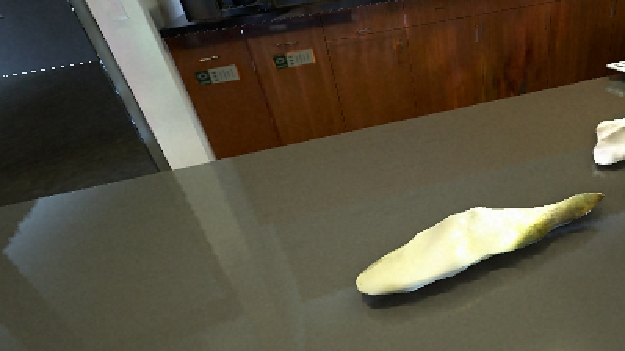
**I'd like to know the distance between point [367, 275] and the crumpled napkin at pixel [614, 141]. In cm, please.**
Approx. 39 centimeters.

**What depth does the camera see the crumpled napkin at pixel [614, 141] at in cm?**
Approx. 45 centimeters.

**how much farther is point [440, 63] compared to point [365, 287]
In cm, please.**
Approx. 185 centimeters.

